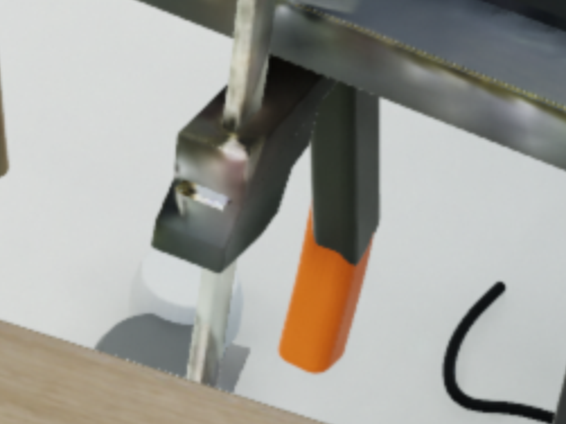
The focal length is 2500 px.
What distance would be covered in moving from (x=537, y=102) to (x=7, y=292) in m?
1.058

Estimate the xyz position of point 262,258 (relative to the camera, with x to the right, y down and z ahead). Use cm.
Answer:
(-1.5, 3.4, 181.4)

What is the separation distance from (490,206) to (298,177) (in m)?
0.147

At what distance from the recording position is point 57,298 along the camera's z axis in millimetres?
1749

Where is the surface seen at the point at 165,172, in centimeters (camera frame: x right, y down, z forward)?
(-8.8, -3.0, 188.3)

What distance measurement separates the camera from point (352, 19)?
751 mm

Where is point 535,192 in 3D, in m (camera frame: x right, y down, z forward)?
(0.193, -0.014, 1.919)

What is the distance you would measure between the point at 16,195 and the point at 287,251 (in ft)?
0.670

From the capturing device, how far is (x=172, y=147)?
190.9cm

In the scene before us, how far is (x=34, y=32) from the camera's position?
201.2 cm

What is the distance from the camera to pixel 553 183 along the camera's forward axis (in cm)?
193.1

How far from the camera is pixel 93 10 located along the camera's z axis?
80.65 inches

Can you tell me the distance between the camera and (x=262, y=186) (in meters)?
0.778

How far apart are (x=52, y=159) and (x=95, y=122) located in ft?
0.196

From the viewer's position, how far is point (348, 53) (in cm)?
75.4

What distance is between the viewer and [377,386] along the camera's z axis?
171.6cm
